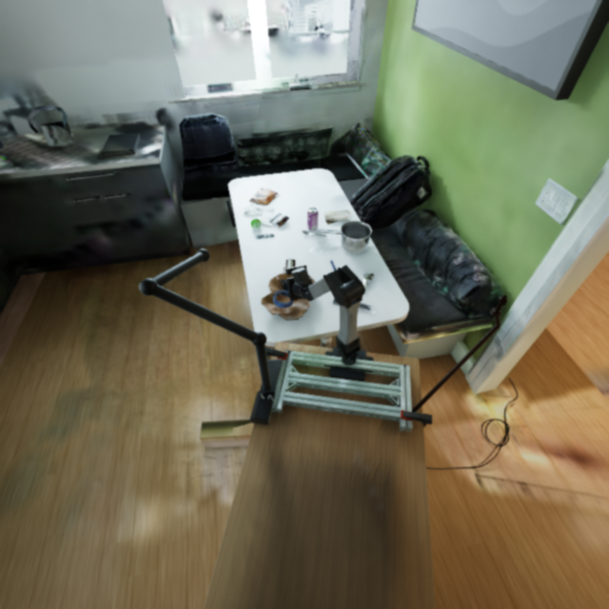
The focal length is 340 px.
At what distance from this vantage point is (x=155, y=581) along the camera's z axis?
154.5 centimetres

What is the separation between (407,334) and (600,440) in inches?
50.41

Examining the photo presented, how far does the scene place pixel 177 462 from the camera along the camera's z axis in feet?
6.201

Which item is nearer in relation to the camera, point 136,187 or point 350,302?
point 350,302

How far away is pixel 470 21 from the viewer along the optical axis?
1743 millimetres

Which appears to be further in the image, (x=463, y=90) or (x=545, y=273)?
(x=463, y=90)

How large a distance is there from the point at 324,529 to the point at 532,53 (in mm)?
1958

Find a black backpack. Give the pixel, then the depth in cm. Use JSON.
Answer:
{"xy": [381, 201], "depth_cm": 226.2}

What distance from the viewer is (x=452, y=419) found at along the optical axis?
203.8 cm

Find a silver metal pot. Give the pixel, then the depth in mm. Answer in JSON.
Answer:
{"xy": [355, 242], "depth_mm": 1876}

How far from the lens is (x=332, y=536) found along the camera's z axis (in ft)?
3.364

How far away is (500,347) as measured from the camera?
1.852 metres

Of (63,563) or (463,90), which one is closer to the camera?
(63,563)

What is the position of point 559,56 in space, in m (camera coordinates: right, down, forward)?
(0.963, -0.938, 1.301)

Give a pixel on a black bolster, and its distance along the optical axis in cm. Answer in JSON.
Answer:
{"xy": [464, 286], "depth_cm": 180.3}

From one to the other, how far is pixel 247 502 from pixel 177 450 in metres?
1.017

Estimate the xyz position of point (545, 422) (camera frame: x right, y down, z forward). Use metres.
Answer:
(1.413, 0.694, 2.015)

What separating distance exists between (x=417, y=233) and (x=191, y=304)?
1661 millimetres

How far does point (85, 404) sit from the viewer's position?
6.988 feet

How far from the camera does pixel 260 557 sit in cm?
99.6
